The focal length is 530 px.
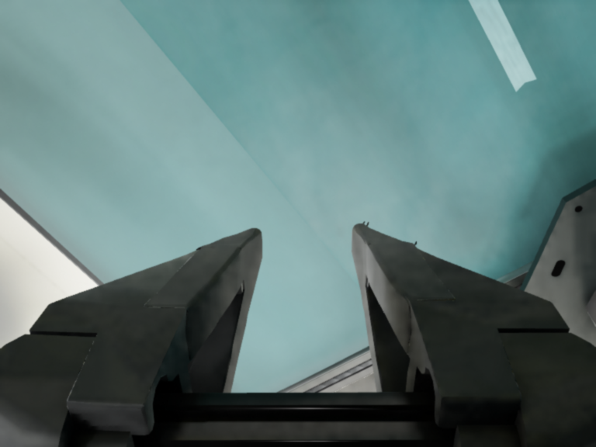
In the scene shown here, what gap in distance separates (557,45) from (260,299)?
0.765 feet

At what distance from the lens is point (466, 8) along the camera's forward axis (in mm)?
269

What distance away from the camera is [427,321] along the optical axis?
0.087m

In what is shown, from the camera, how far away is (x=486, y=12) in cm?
27.0

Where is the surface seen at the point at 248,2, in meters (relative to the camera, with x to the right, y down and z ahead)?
(-0.025, -0.112, 0.270)

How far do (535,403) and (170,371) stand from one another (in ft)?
0.180

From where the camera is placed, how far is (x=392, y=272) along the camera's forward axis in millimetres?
110

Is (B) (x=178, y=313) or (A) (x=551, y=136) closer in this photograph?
(B) (x=178, y=313)

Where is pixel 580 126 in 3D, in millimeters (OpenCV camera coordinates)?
(159, -54, 299)

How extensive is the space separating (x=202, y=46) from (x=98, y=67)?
5.8cm

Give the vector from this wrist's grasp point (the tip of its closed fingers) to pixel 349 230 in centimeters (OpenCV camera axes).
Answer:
(3.0, 0.0, 16.8)

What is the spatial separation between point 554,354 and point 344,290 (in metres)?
0.278

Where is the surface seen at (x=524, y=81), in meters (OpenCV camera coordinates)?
(0.122, -0.077, 0.287)

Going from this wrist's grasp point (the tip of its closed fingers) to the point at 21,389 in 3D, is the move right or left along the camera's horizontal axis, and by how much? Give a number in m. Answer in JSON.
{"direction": "left", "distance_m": 0.043}

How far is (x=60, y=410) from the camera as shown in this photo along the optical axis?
2.94 inches

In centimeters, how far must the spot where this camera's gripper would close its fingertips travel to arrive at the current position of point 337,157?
15.1

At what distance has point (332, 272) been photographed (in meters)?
0.351

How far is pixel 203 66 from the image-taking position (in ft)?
0.939

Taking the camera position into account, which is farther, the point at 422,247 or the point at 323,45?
the point at 422,247

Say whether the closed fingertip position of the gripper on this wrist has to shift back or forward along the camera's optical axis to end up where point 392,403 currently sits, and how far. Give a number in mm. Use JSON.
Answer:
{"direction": "back", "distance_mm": 81}

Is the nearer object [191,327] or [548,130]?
[191,327]

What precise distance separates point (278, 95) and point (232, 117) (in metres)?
0.030

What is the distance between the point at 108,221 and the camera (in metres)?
0.335

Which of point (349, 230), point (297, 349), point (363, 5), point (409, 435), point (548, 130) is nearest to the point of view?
point (409, 435)

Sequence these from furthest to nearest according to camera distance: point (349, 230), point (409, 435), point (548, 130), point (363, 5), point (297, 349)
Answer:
point (297, 349) → point (349, 230) → point (548, 130) → point (363, 5) → point (409, 435)

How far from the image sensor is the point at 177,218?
333 millimetres

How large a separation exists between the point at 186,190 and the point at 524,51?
0.205 meters
